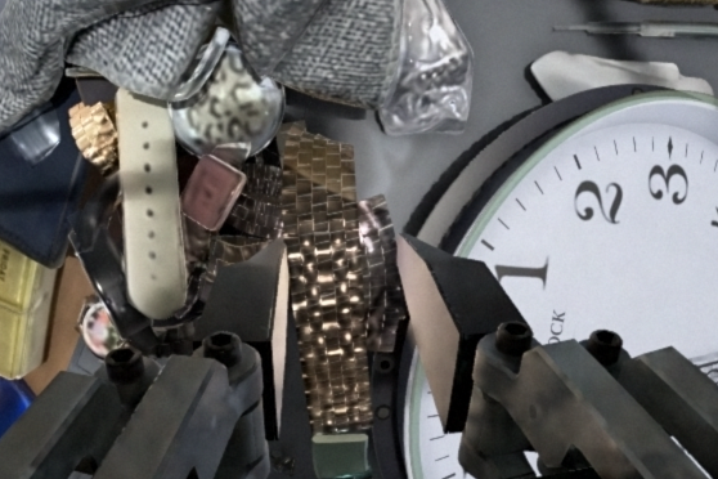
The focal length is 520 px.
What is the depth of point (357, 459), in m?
0.137
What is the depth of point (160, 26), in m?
0.142
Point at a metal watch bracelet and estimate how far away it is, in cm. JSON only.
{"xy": [349, 238], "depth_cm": 12.1}
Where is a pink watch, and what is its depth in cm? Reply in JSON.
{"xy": [209, 207], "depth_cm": 17.3}
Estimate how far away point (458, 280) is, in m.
0.091
